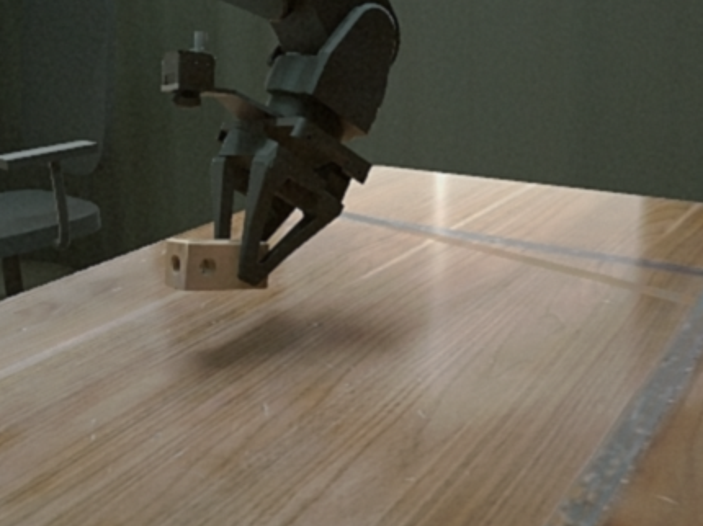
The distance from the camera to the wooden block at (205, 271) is 21.7 inches.
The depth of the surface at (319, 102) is 21.8 inches.
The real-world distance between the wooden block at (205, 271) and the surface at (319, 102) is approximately 5.1 inches.
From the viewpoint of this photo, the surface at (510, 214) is 34.5 inches away.
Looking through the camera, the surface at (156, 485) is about 16.6 inches away.
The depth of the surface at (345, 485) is 16.7 inches.
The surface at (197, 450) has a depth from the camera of 17.9 inches.
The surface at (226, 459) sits 17.5 inches from the camera.
